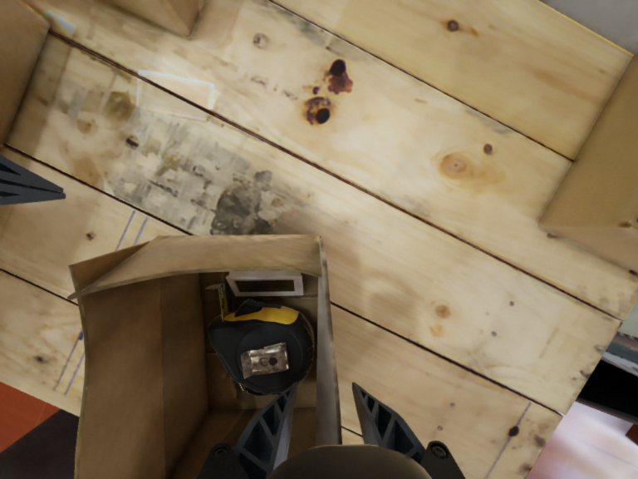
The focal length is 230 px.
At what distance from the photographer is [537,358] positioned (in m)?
0.228

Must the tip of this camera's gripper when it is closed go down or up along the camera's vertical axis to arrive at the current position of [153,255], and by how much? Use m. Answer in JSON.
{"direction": "up", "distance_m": 0.085}

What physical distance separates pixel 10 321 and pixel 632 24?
62.4 cm

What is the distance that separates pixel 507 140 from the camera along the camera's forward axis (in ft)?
0.697

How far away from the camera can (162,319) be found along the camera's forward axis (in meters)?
0.158

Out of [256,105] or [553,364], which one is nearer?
[256,105]

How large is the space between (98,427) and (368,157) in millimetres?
248

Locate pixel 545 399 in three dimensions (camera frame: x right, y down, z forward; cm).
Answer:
(22.9, 16.2, 23.2)

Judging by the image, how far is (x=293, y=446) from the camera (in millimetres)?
189

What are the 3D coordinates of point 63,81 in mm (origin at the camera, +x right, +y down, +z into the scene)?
(-231, -143, 206)

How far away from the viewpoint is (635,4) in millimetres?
182

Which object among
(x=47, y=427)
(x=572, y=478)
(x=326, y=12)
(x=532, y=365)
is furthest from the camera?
(x=572, y=478)

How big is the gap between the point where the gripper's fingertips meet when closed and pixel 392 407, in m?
0.135

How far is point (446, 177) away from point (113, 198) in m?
0.314

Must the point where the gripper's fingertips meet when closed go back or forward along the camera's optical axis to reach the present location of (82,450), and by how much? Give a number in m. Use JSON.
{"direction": "back", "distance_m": 0.044}

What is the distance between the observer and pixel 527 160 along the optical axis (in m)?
0.214

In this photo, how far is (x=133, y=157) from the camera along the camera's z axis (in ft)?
0.694

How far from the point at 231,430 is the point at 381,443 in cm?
17.3

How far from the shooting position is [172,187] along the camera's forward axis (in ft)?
0.702

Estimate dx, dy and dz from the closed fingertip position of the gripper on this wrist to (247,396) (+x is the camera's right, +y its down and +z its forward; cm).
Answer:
(-7.5, 6.1, 7.9)

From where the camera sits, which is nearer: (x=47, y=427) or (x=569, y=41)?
(x=569, y=41)

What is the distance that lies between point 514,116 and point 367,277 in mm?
201

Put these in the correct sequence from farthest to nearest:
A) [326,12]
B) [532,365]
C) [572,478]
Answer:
[572,478], [532,365], [326,12]

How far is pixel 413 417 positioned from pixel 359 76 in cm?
33.5

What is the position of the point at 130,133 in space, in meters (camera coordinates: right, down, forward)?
(-0.173, -0.097, 0.210)

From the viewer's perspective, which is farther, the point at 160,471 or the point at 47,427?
the point at 47,427

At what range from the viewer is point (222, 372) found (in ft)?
0.732
